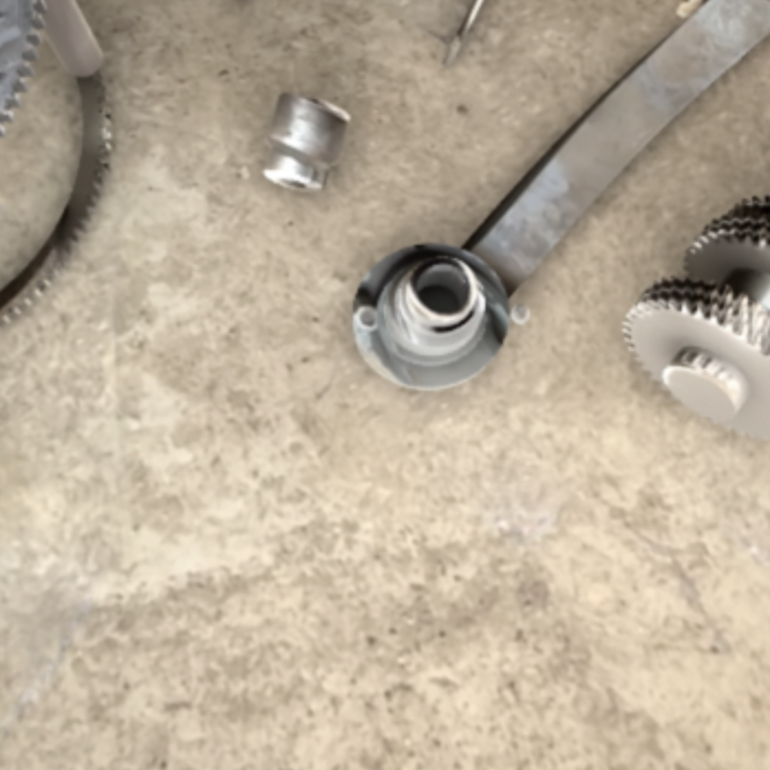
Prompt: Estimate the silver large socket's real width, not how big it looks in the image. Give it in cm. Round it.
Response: Roughly 6 cm.

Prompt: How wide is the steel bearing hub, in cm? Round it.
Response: Roughly 13 cm.

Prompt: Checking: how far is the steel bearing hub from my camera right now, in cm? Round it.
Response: Roughly 104 cm.

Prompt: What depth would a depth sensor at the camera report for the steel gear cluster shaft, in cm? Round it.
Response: Roughly 97 cm.

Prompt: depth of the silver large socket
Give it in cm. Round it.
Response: Roughly 106 cm.

